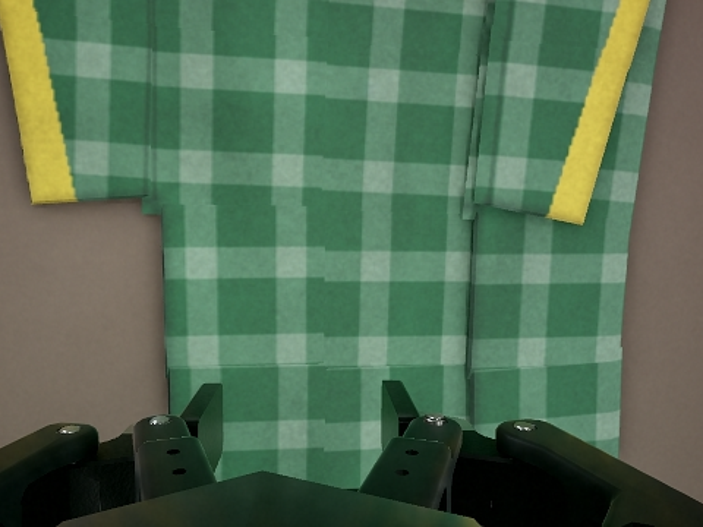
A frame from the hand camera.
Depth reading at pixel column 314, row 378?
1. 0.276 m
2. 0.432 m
1. 0.276 m
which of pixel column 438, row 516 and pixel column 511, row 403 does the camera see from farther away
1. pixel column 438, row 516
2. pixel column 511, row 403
2. pixel column 511, row 403
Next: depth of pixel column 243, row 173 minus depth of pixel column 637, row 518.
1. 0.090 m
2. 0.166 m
2. 0.166 m
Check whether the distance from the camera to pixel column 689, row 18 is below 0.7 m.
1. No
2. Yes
2. Yes
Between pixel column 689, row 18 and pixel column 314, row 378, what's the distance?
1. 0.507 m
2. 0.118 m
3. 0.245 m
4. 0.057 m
3. 0.245 m
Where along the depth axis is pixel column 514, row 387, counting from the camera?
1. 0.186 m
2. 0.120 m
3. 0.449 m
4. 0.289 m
4. 0.289 m
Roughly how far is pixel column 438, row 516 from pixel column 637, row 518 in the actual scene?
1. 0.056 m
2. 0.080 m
1. 0.056 m
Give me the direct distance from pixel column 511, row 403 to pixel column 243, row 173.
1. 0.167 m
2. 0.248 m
1. 0.167 m
